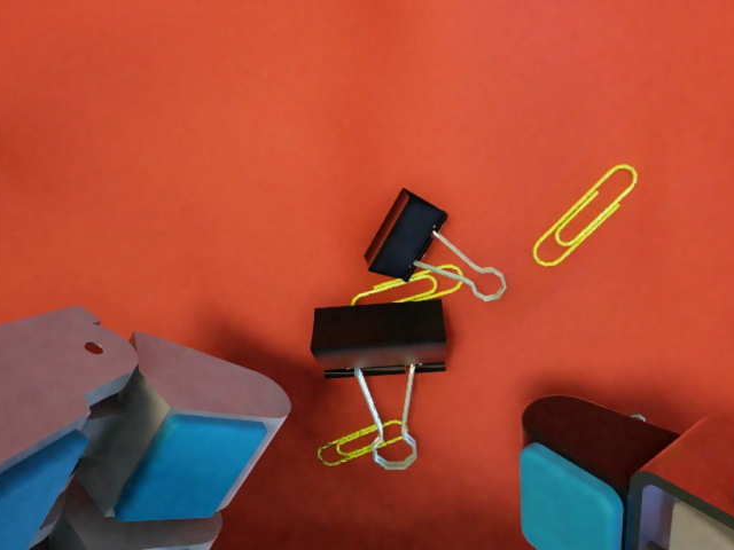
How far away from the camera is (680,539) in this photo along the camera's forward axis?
72mm

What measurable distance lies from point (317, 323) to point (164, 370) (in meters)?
0.038

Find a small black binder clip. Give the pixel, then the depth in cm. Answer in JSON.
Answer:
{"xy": [412, 242], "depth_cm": 11.2}

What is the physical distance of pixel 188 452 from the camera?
0.284 feet

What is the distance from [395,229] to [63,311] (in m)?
0.062

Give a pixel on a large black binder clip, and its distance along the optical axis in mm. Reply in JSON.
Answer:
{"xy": [345, 332], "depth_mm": 117}

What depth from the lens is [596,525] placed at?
0.262ft

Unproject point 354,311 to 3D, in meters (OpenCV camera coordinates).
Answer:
(-0.003, 0.008, 0.121)

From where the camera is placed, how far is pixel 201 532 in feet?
0.345

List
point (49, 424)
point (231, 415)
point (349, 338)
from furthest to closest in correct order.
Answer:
point (349, 338), point (231, 415), point (49, 424)

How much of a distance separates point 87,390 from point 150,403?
1.2cm

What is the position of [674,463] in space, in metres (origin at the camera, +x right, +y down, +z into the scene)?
(0.043, 0.027, 0.073)

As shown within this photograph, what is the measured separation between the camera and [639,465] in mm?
81

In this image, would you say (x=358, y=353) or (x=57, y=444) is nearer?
(x=57, y=444)

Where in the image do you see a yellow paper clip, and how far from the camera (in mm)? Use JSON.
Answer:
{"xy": [595, 224], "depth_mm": 112}

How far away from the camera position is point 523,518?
9.5cm

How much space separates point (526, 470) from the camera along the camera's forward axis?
0.090 metres

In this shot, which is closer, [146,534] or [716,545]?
[716,545]

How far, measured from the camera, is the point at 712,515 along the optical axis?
2.59 inches
